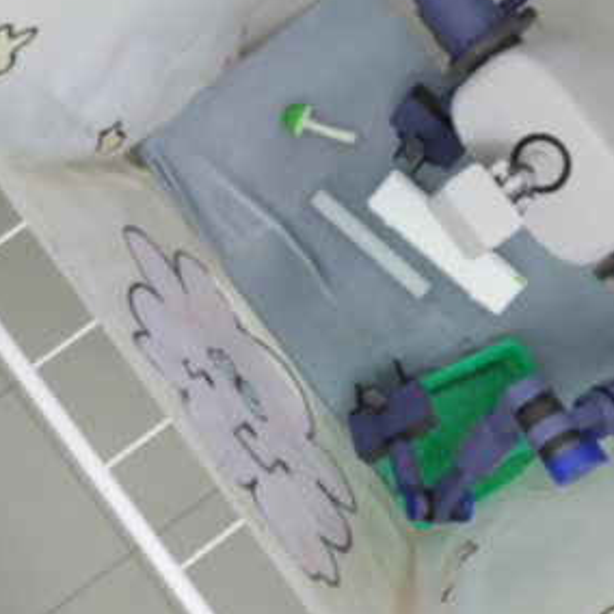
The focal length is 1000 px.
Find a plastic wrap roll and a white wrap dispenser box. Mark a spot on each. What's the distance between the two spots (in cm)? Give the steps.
Plastic wrap roll: pixel (375, 251), depth ≈ 202.9 cm
White wrap dispenser box: pixel (409, 202), depth ≈ 197.6 cm
Offset in the image plane ≈ 11.2 cm
Depth offset = 202.9 − 197.6 = 5.3 cm
Straight-line distance = √(offset in the image plane² + depth offset²) = √(11.2² + 5.3²) = 12.4 cm
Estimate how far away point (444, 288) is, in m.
2.053
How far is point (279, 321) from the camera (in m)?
2.094
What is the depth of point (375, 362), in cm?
207.3
